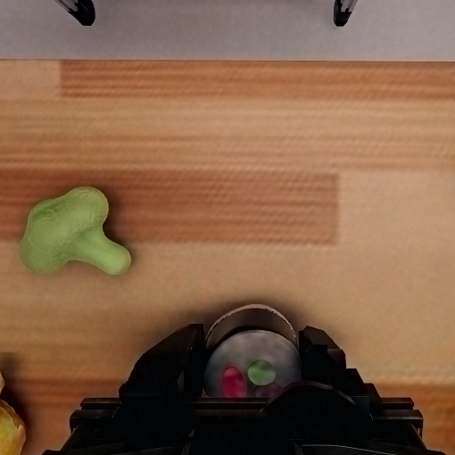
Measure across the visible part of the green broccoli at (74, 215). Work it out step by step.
Real span ≈ 2.8 cm
Edges: (74, 259), (75, 188)
Span in the image = √((75 − 74)² + (259 − 188)²) = 71 px
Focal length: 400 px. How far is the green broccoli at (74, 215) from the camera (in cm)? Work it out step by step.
Distance = focal length × real span ÷ span in the image = 400 × 2.8 ÷ 71 = 15.8 cm
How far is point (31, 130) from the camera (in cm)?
16.7
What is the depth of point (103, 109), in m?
0.17
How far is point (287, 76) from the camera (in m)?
0.16
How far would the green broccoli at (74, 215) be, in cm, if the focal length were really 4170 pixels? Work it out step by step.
Distance = focal length × real span ÷ span in the image = 4170 × 2.8 ÷ 71 = 164.5 cm
